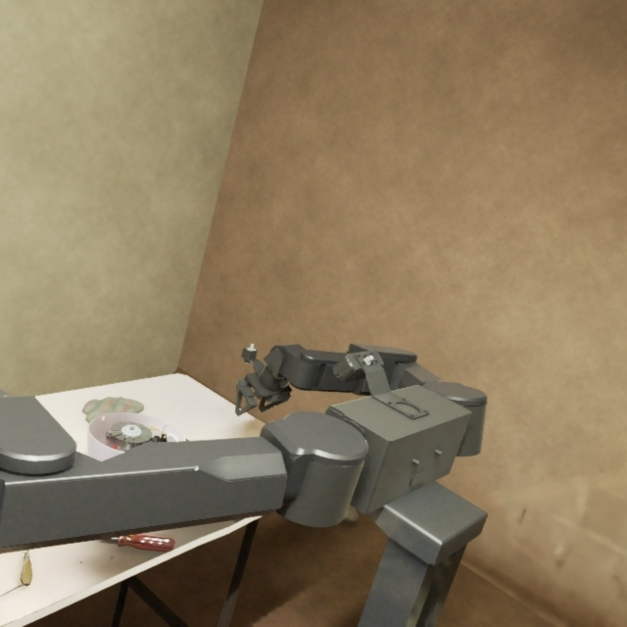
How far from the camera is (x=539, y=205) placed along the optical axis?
2688 mm

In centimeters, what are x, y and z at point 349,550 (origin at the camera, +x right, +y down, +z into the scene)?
(15.2, 100.4, 279.0)

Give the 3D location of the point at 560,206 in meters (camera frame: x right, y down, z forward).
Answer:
(0.993, -0.431, 2.638)

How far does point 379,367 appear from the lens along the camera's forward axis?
41.98 inches

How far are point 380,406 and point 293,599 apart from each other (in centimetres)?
167.8

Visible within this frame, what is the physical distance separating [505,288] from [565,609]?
1347mm

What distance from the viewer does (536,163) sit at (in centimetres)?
268.7

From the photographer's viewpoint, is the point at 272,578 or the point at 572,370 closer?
the point at 272,578

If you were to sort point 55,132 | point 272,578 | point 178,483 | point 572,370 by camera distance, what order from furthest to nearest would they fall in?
point 55,132, point 572,370, point 272,578, point 178,483

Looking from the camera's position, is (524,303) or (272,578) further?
(524,303)

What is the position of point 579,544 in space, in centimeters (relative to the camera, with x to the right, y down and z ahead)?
(107.6, 93.3, 265.9)

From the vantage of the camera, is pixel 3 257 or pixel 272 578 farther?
pixel 3 257

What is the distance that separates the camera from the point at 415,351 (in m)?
3.06

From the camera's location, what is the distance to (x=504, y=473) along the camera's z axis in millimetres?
2834

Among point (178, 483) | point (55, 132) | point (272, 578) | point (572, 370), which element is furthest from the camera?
point (55, 132)

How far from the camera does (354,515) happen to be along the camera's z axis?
9.355 ft

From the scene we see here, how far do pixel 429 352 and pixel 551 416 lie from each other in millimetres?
598

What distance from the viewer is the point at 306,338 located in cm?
344.1

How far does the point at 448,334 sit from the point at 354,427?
6.933 ft

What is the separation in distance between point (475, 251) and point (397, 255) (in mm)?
389

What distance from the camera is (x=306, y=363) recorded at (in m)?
1.37

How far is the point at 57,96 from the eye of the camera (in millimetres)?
2828

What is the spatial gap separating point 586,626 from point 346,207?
83.03 inches
